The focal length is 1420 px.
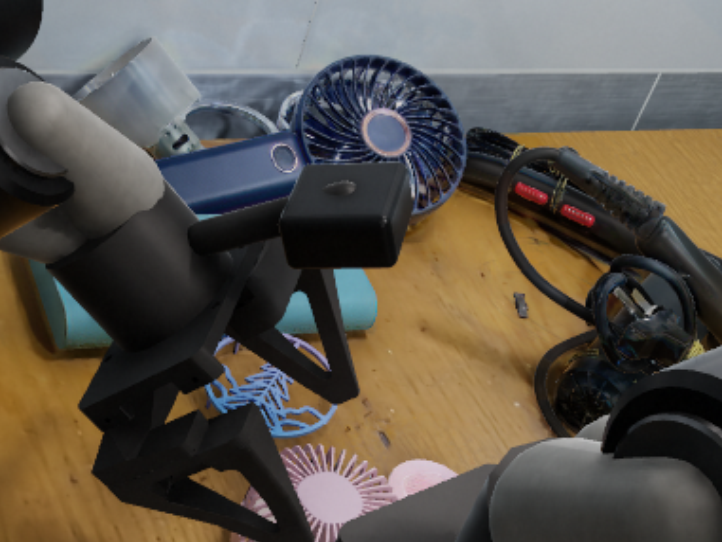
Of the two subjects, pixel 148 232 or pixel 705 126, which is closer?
pixel 148 232

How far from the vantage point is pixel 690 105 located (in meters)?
1.080

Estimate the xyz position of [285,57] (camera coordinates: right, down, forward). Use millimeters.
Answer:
(-47, -131, 882)

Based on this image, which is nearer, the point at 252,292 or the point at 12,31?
the point at 12,31

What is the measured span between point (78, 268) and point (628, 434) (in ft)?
0.934

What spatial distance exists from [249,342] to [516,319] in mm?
222

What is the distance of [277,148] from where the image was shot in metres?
0.796

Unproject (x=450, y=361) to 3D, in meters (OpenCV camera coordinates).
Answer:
(0.048, 0.049, 0.766)

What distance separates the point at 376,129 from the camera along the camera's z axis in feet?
2.684

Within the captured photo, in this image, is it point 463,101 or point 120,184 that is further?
point 463,101

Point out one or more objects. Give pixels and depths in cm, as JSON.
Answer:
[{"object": "black coiled cord", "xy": [656, 342], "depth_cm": 69.0}]

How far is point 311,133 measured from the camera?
0.832 m

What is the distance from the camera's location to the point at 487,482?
359 millimetres

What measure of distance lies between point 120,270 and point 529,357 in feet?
1.047

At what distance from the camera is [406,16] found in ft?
2.951

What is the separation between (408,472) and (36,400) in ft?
0.577

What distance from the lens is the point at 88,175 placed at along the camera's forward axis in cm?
50.6

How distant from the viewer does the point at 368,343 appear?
75.8cm
